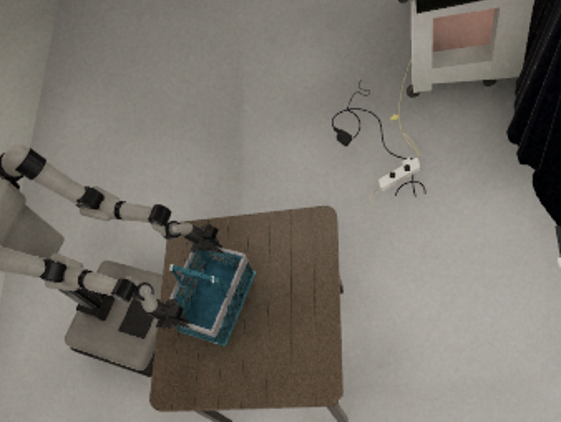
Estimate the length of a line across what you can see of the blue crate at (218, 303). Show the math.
Physical span ≈ 25.1 cm
Edges: (177, 281), (243, 302)
Span in the image = sqrt((243 - 177)^2 + (302 - 281)^2) = 69 px
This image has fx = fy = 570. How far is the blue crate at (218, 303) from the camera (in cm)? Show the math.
Distance = focal length * physical span / span in the image = 570 * 25.1 / 69 = 207.3 cm
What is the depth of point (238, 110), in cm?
338.0
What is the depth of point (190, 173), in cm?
327.4
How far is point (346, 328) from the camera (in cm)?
266.3
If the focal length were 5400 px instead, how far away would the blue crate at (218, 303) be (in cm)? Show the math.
Distance = focal length * physical span / span in the image = 5400 * 25.1 / 69 = 1964.3 cm
